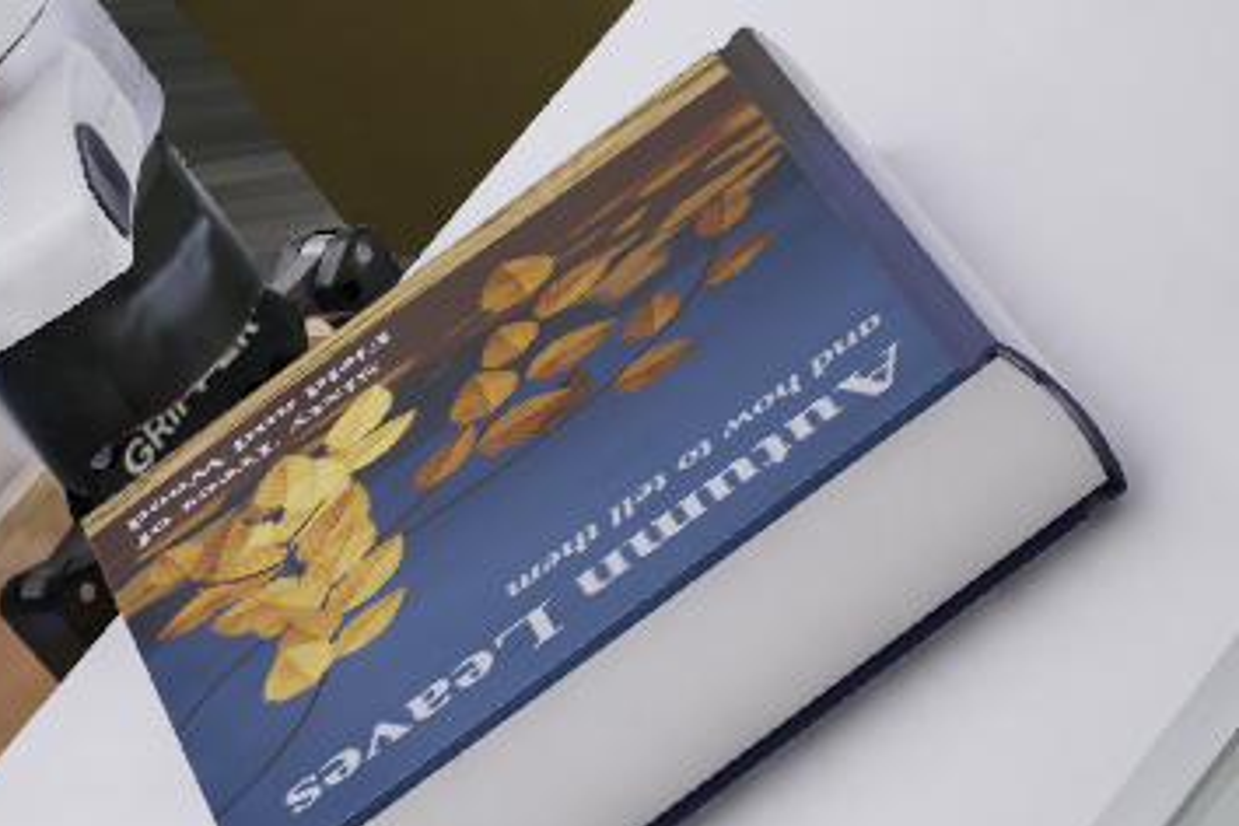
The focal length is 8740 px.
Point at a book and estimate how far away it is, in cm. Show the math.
Location: (446, 708)
Edges: (207, 801), (951, 245)
Apparent size = sqrt((951 - 207)^2 + (801 - 245)^2) = 929 px
Actual size ≈ 19.5 cm
Depth = focal length * actual size / apparent size = 8740 * 19.5 / 929 = 183.5 cm
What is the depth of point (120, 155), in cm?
210.9
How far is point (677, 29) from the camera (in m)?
2.133
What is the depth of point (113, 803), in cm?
199.1
